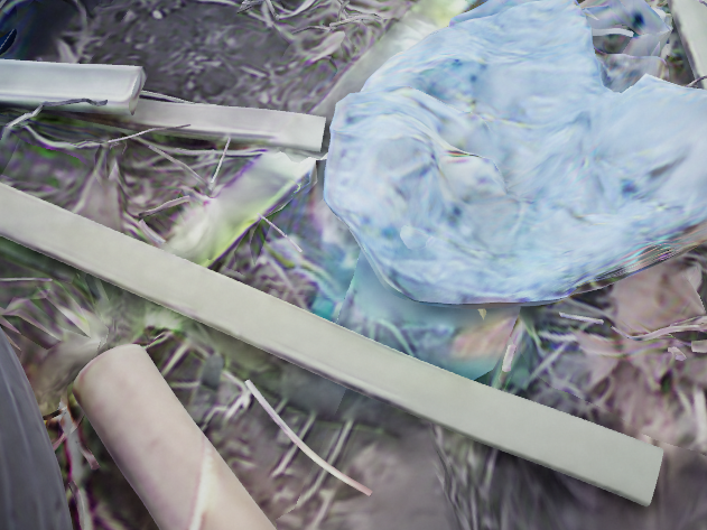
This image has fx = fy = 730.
Say how much deeper the long flat strip @ (205, 294) sits than the short tube @ (173, 453).
5.8 cm
How far is the light blue plastic bag @ (522, 110) from where the picture was taken?
40.9 cm
Find the depth of the thin pale strand @ (285, 429).
35.2 cm
